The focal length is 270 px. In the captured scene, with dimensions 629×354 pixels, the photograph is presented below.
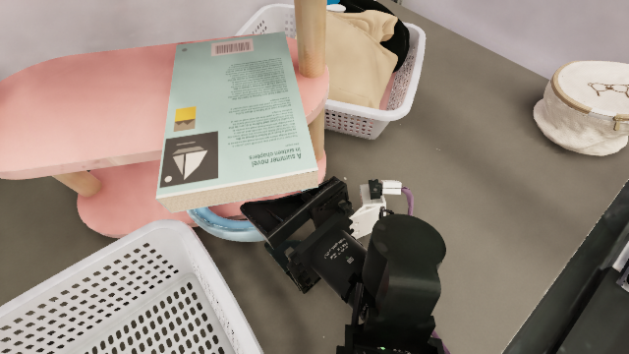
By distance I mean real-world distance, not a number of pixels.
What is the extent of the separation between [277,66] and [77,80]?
0.800 ft

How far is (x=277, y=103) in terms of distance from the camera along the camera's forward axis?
0.256 m

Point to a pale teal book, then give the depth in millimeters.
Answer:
(253, 131), 239 millimeters

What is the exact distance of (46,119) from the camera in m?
0.286

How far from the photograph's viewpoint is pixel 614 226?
0.427m

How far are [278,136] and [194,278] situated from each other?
10.46 inches

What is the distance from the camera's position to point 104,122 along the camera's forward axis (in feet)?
0.927

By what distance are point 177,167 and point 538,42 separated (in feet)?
2.687

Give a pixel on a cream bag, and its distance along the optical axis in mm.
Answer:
(574, 97), 447 mm

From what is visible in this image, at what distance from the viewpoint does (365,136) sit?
50.1cm

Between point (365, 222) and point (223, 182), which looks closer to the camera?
point (223, 182)

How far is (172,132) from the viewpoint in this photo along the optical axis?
240mm

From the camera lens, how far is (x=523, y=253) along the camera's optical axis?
1.294 ft

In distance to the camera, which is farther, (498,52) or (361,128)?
(498,52)

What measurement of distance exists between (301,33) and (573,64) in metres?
0.536

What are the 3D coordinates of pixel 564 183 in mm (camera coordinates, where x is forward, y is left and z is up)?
(456, -421, -11)

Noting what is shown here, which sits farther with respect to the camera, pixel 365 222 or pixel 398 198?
pixel 398 198

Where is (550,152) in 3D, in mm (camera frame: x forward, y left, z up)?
(490, -427, 44)

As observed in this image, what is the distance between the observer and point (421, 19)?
734 mm
